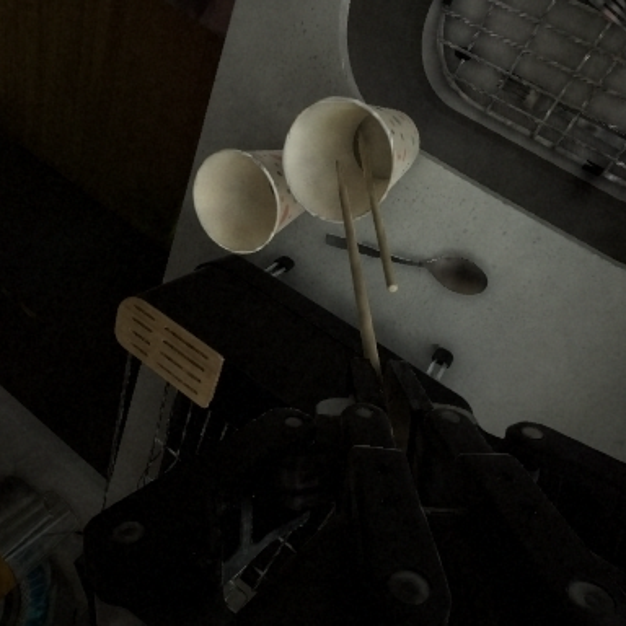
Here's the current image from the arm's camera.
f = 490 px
- Determine the vertical component, in the gripper camera image, of the paper cup at [264, 202]'s offset from the gripper's pointing line. Tell me briefly.
- Moving 3.4 centimetres up aligns it.
- Is the slotted wooden block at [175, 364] further left than the gripper is? (yes/no)
- yes
- I need to line up with the paper cup at [264, 202]. How far sideways? Tell me briefly.
- About 5.4 centimetres left, I think.
- Along the line the hand is pointing, how far ahead of the fingertips does the slotted wooden block lie? Tell me briefly.
- Roughly 22.1 centimetres ahead of the tips.
